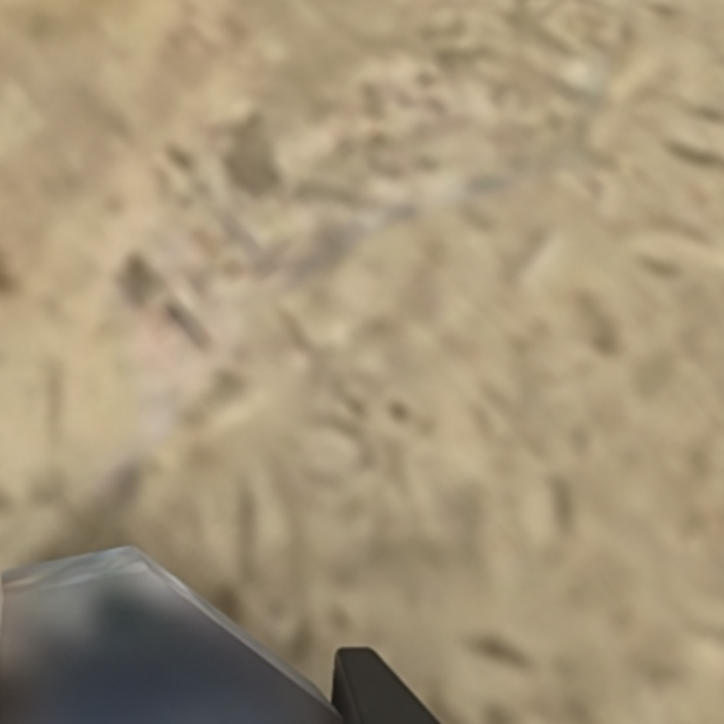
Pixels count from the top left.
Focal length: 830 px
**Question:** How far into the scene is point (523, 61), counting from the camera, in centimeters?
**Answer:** 16.3 centimeters

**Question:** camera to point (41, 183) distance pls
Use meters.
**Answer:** 0.138 meters

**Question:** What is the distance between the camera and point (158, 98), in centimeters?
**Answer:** 14.6 centimeters

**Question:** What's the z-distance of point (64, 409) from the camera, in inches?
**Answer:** 5.1 inches

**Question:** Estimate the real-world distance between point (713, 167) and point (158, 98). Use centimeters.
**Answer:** 10.1 centimeters

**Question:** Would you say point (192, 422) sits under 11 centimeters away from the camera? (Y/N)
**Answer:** N

